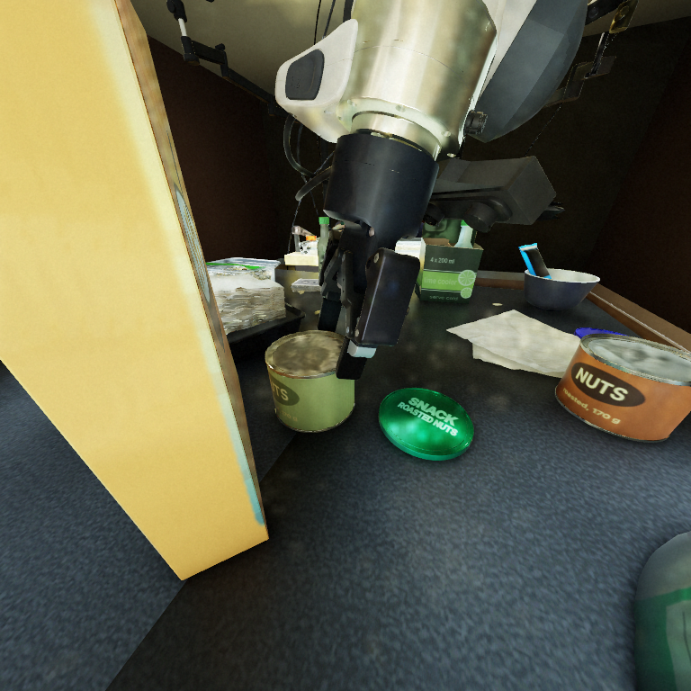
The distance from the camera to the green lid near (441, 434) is 214 millimeters.
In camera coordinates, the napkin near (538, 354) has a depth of 325 millimeters.
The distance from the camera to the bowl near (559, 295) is 443 millimeters.
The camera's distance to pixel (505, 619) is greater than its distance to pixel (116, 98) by 67 millimeters.
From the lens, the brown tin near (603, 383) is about 213 millimeters away.
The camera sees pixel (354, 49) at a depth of 132 millimeters.
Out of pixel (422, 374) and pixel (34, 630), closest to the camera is pixel (34, 630).
